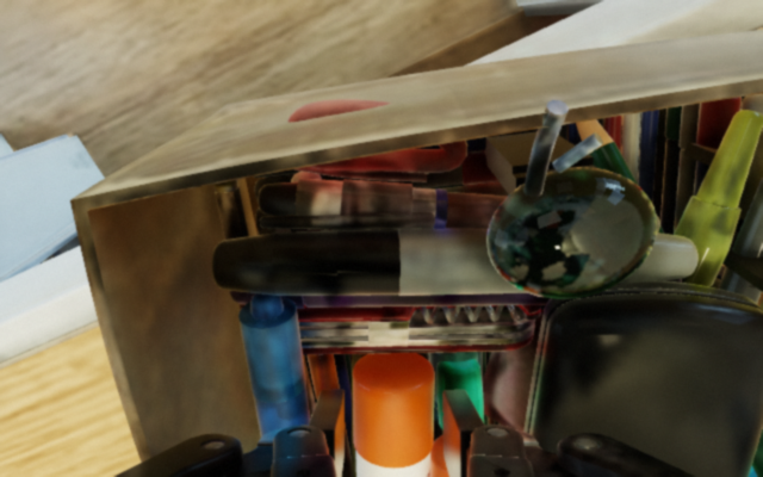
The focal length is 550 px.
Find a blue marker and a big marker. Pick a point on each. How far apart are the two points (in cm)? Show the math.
Blue marker: pixel (281, 403), depth ≈ 15.9 cm
Big marker: pixel (353, 256), depth ≈ 14.3 cm
Gap in the image plane ≈ 4.8 cm
Depth gap = 15.9 - 14.3 = 1.6 cm
Total distance = √(gap in the image plane² + depth gap²) = √(4.8² + 1.6²) = 5.1 cm
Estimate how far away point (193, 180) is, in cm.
10.2
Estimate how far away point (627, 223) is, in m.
0.12
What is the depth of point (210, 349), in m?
0.16
